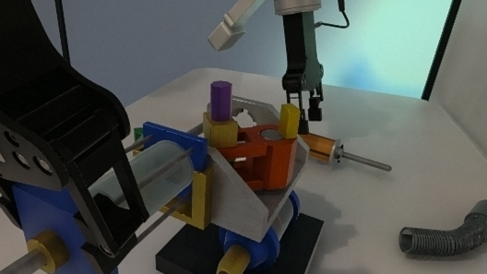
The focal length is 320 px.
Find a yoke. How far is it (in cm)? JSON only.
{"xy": [268, 163], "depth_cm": 22.5}
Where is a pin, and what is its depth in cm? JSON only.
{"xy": [219, 113], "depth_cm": 20.6}
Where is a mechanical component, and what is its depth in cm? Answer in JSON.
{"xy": [242, 241], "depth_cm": 22.7}
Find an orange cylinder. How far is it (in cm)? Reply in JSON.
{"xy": [331, 148], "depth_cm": 42.4}
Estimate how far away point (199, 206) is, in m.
0.202
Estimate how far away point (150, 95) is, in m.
0.639
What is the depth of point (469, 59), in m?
0.650
